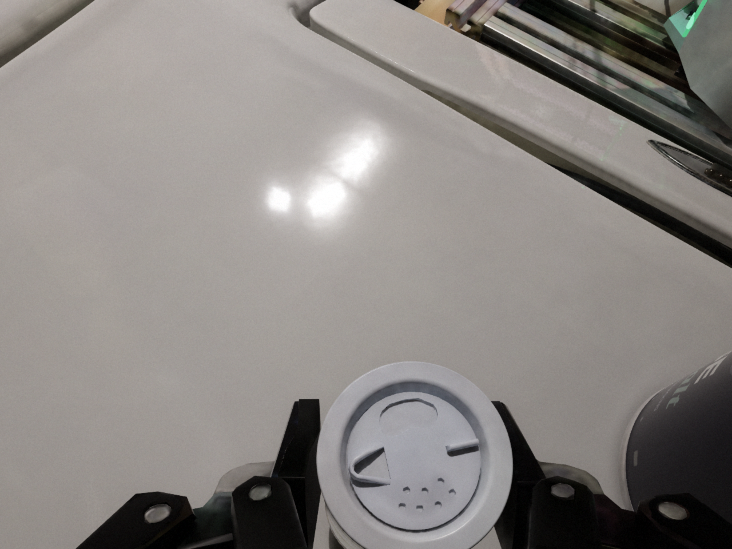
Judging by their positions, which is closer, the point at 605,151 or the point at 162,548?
the point at 162,548

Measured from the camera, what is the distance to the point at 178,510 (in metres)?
0.109

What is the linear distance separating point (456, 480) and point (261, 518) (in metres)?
0.041

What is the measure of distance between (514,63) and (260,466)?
35.1 cm

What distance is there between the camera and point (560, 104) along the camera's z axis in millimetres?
363

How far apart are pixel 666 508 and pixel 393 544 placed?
5.1 cm

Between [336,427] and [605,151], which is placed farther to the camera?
[605,151]

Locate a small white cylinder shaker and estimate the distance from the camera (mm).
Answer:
[384, 457], 125 mm

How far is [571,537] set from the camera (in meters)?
0.101

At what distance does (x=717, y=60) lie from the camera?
1.440 feet

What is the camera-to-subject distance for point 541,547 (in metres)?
0.094

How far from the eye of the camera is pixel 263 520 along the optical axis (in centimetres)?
10.6

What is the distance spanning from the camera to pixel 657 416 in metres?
0.204

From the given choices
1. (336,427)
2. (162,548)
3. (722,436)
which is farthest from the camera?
(722,436)

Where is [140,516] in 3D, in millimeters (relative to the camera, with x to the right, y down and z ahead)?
(-41, 44, 108)

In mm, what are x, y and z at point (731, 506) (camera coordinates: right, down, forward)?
(97, 62, 157)

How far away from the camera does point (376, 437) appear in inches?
4.95
